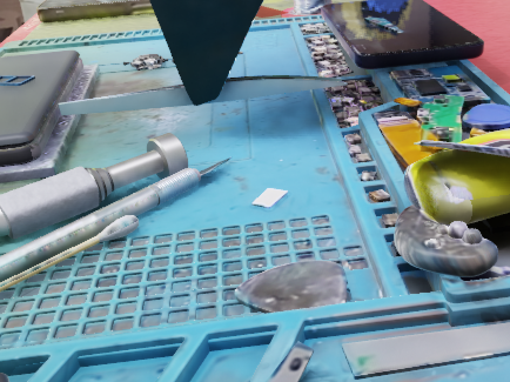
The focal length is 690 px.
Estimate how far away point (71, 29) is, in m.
0.572
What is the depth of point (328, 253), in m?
0.225
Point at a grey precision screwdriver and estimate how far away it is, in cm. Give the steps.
Location: (27, 207)
Endpoints: (27, 184), (43, 227)
Size in the image = sqrt((43 - 27)^2 + (227 - 184)^2) = 46 px
True size ≈ 1.6 cm
Distance from the camera = focal length * true size / size in the image = 690 * 1.6 / 46 = 24.0 cm
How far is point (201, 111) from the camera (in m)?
0.360
